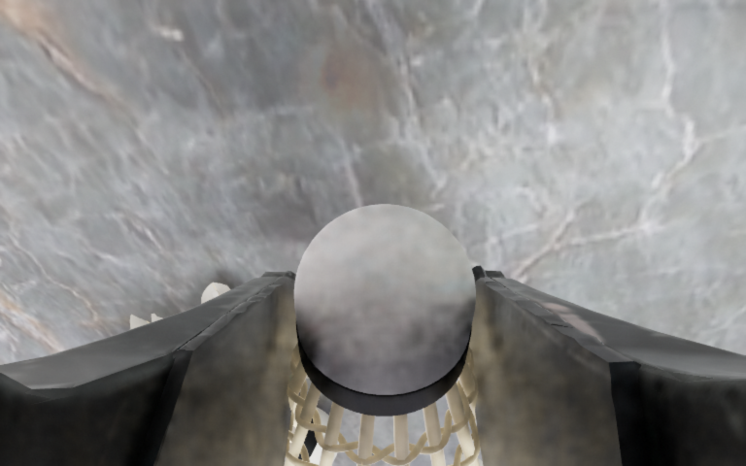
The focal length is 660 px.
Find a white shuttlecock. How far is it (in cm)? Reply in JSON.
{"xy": [379, 317], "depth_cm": 8.2}
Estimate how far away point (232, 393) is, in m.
0.074
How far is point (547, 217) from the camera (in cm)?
17.5
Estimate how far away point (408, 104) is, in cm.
15.7
